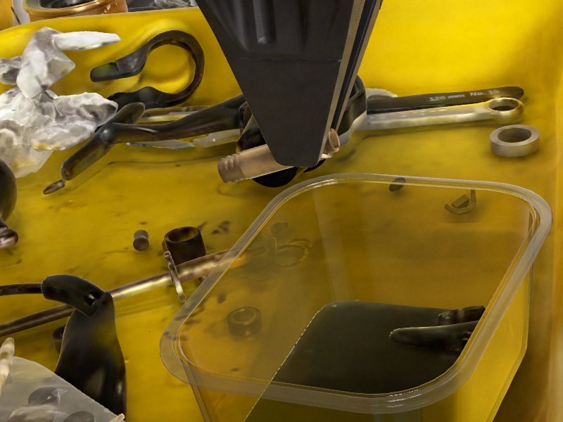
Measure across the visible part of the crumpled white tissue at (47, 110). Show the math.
Physical size ≈ 6.1 cm
Opposite edges: (42, 165), (56, 30)
Size in pixels = √((56 - 42)² + (165 - 30)²) = 136 px
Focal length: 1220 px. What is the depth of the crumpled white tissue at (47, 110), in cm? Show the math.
Depth = focal length × physical size / size in pixels = 1220 × 6.1 / 136 = 54.7 cm
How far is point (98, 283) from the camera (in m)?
0.434
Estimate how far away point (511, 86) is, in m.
0.504
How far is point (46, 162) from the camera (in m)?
0.536
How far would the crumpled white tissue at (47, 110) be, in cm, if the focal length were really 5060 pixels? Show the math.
Depth = focal length × physical size / size in pixels = 5060 × 6.1 / 136 = 227.0 cm
